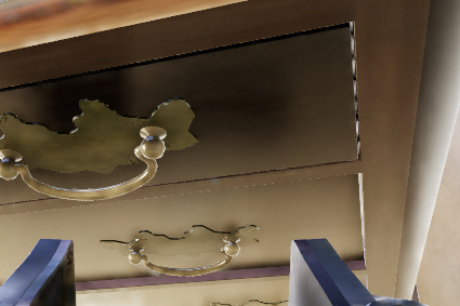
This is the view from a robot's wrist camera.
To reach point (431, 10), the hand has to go right.
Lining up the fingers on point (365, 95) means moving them 6 cm right and 4 cm up.
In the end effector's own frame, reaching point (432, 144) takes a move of 10 cm right, 2 cm up and 10 cm forward.
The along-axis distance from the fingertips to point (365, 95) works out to 7 cm.
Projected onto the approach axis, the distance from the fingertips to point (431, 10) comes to 4 cm.
